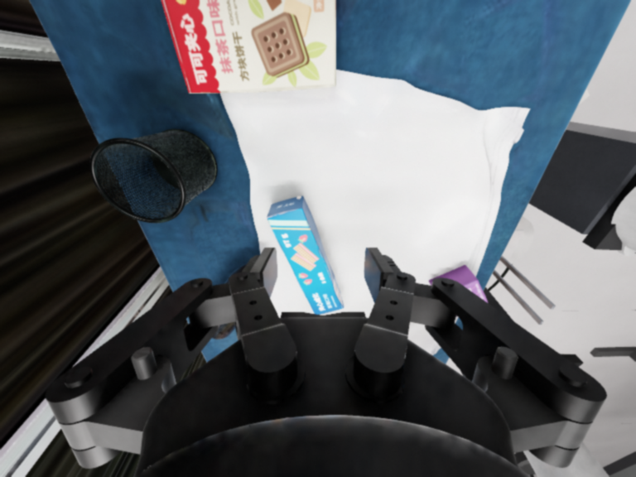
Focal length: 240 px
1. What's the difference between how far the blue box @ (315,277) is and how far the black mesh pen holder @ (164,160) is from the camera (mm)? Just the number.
148
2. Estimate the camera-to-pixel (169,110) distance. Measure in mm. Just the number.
292
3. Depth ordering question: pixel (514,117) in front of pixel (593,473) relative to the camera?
Yes.
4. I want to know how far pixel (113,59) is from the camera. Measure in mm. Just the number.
264
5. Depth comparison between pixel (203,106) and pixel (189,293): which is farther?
pixel (203,106)
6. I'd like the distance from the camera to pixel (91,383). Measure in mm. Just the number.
59
